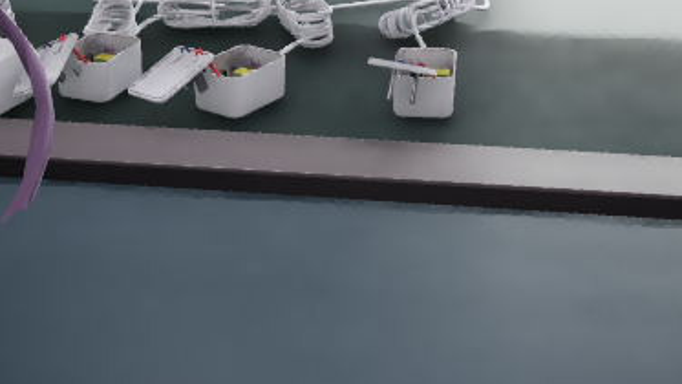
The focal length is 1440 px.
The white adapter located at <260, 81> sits 81 cm from the camera.
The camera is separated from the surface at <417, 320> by 61 cm.
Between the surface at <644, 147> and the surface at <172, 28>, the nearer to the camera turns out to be the surface at <644, 147>.
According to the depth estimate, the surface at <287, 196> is 72 cm from the camera.
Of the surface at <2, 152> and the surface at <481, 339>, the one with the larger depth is the surface at <2, 152>.
